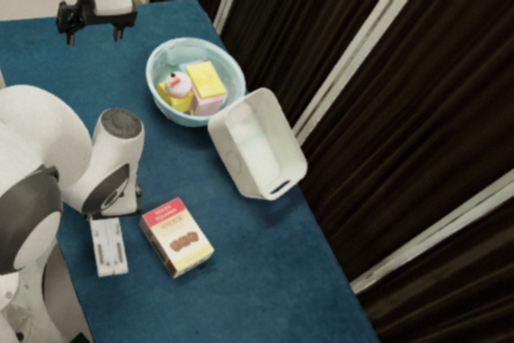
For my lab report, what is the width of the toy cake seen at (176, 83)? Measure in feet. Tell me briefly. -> Close to 0.2ft.
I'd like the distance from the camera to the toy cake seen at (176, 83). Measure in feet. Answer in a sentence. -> Its depth is about 4.6ft.
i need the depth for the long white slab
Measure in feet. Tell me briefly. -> 3.8ft from the camera.
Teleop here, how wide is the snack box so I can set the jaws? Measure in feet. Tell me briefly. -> 0.4ft, roughly.
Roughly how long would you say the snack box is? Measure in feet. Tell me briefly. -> Around 0.5ft, longest side.
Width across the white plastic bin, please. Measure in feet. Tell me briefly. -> Roughly 0.6ft.
